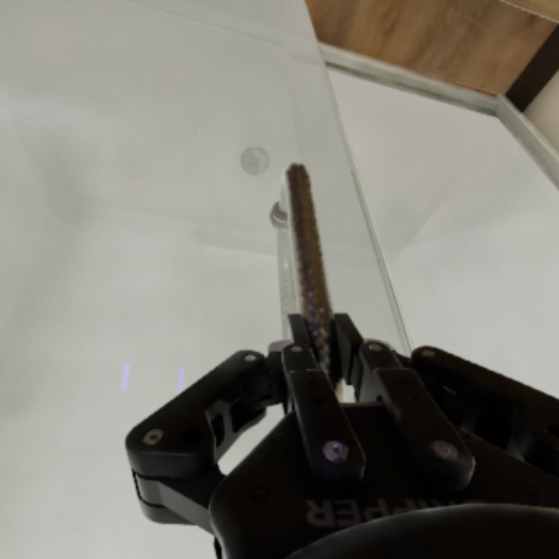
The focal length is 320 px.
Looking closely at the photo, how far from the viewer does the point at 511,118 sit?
114.5 cm

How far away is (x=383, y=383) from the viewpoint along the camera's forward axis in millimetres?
95

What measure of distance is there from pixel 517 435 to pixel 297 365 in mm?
67

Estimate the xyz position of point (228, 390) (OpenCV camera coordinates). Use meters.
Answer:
(-0.018, 0.039, 0.097)

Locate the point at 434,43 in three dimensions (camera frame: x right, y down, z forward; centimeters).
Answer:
(44.7, -66.8, 110.5)

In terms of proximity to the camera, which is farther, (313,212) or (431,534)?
(313,212)

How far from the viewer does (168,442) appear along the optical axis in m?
0.072

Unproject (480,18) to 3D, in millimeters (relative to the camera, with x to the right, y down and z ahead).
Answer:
(559, -706, 1073)

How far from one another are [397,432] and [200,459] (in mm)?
53

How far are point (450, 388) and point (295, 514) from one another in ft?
0.275

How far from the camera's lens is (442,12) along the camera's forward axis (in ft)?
3.460

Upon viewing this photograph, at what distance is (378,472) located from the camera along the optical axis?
0.069 m

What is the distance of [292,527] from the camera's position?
0.181 feet

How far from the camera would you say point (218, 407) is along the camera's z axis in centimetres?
9.3

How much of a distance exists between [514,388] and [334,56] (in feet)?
3.830

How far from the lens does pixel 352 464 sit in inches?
2.50

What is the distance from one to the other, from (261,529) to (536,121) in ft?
4.533

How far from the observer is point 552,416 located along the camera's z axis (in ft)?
0.284
